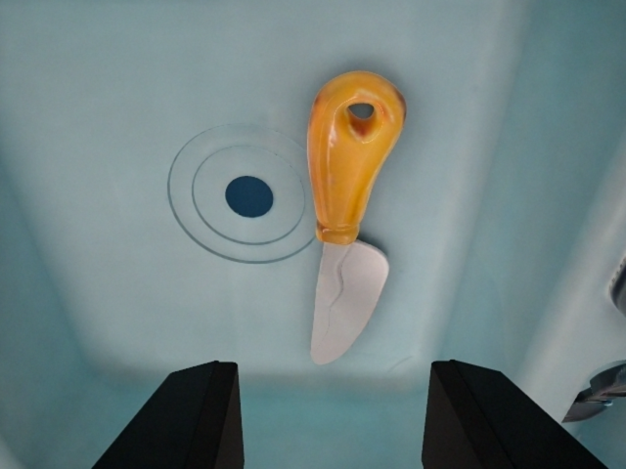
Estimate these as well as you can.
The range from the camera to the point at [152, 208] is 15.9 cm.
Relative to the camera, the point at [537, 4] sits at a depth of 10.9 cm.
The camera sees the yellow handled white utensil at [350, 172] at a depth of 13.4 cm.
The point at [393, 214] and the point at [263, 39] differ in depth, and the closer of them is the point at [263, 39].
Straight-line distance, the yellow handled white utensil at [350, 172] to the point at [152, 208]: 7.7 cm.
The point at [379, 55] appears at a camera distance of 12.7 cm.
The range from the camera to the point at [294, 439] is 18.9 cm.
